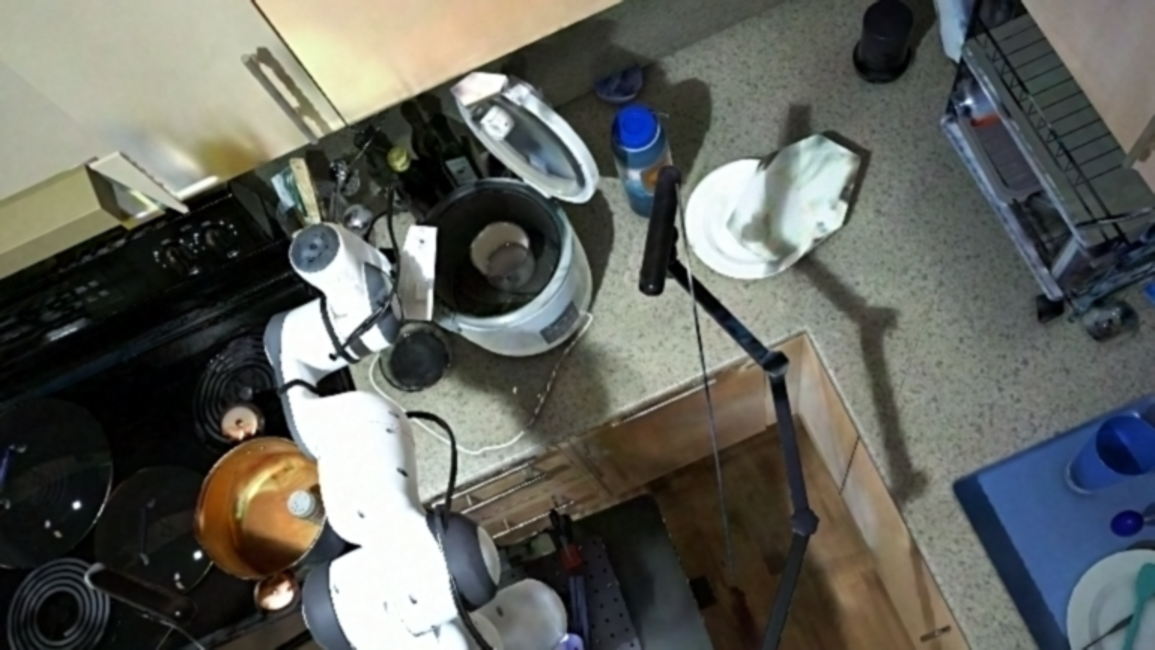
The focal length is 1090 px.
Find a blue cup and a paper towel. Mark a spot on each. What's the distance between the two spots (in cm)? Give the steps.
Blue cup: at (1128, 437), depth ≈ 169.5 cm
Paper towel: at (811, 185), depth ≈ 190.7 cm
Difference across the image ≈ 61.1 cm
Depth difference = 190.7 - 169.5 = 21.2 cm
Total distance = √(difference across the image² + depth difference²) = √(61.1² + 21.2²) = 64.7 cm
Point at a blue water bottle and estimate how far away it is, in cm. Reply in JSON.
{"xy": [645, 143], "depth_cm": 175.4}
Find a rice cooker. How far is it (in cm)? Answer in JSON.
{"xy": [521, 142], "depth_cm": 175.4}
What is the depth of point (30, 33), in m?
1.122
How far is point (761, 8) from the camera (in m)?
2.080
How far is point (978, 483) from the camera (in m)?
1.879
